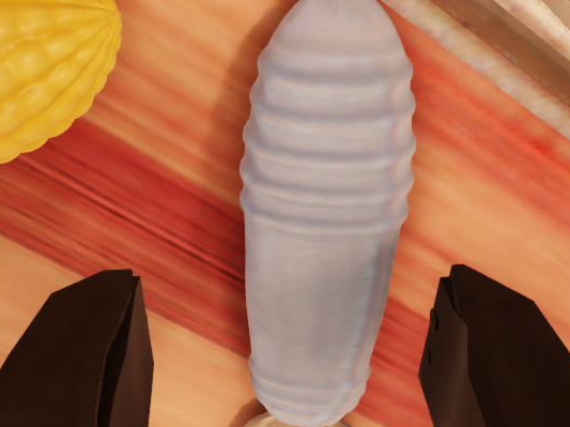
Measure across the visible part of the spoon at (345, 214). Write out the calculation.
True size ≈ 2.4 cm
Opposite edges: (244, 214), (407, 214)
Size in the image = 407 - 244 = 163 px
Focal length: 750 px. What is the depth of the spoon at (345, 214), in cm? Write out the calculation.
Distance = focal length · true size / size in the image = 750 · 2.4 / 163 = 11.0 cm
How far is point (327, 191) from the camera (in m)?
0.103
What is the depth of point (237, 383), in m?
0.155
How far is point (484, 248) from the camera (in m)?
0.131
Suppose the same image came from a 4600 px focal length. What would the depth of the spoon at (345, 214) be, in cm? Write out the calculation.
Distance = focal length · true size / size in the image = 4600 · 2.4 / 163 = 67.7 cm
